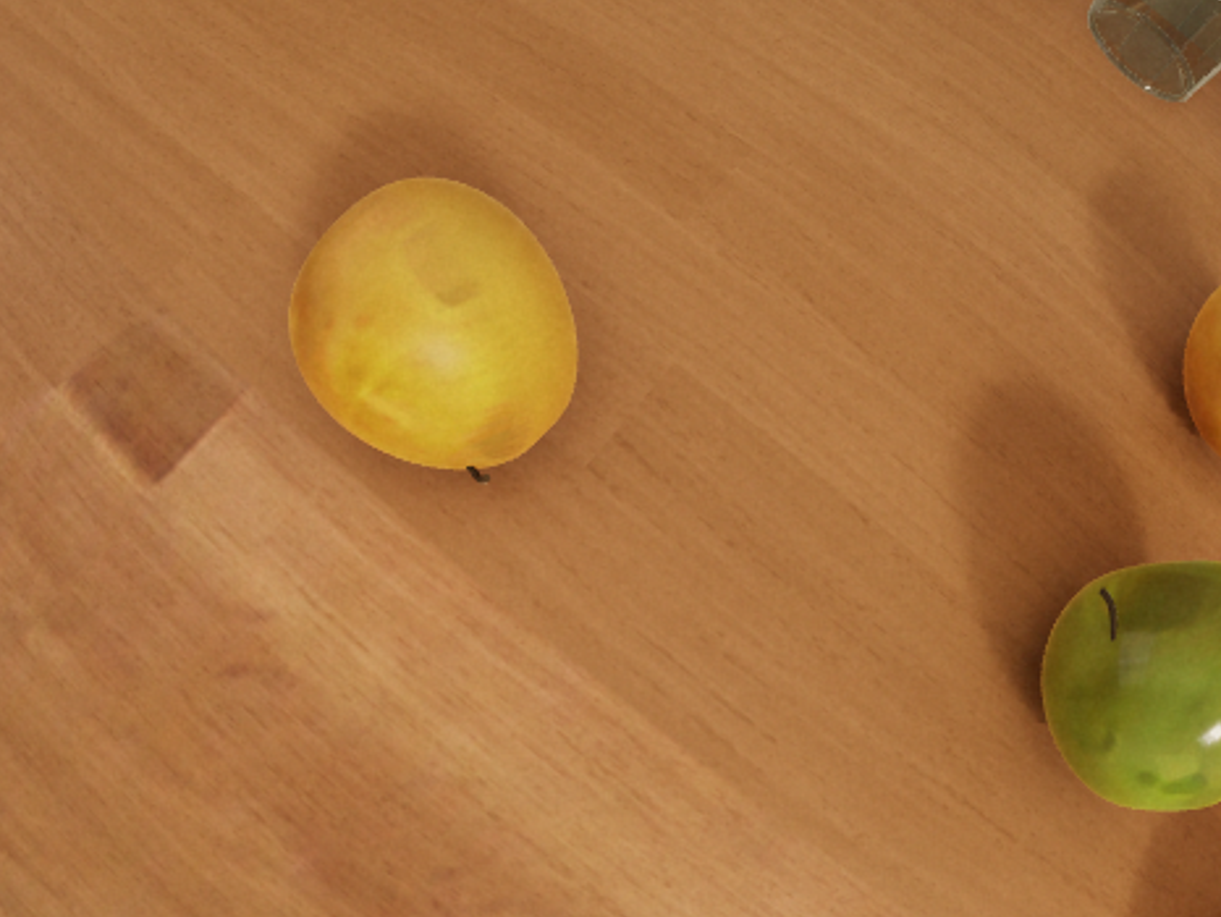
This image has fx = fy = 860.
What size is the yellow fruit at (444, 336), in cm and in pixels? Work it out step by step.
Actual span ~ 7.6 cm
Endpoints: (332, 225), (542, 434)
Span in the image = sqrt((542 - 332)**2 + (434 - 225)**2) = 296 px
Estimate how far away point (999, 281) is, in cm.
30.2
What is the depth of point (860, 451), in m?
0.272
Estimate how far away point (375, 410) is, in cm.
21.0
